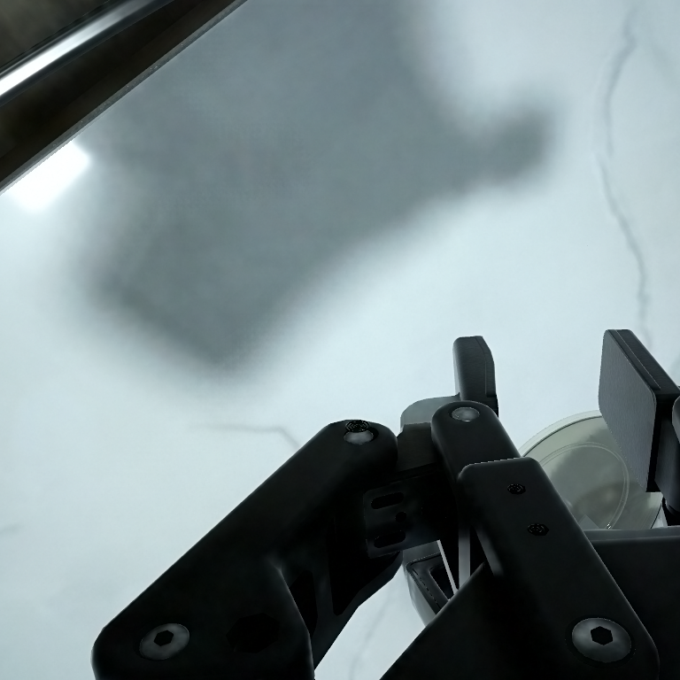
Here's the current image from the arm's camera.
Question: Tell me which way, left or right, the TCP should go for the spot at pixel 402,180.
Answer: left

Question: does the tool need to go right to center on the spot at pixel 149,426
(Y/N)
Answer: N.

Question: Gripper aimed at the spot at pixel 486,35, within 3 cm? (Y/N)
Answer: N.

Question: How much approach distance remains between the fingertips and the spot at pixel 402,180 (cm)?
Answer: I'd say 14.8 cm.

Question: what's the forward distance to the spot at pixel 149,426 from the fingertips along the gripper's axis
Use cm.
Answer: Close to 10.7 cm.

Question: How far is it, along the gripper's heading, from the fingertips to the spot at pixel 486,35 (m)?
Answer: 0.162 m ahead.

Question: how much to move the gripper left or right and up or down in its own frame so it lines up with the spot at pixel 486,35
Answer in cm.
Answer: Move 0.2 cm right and 7.6 cm up.

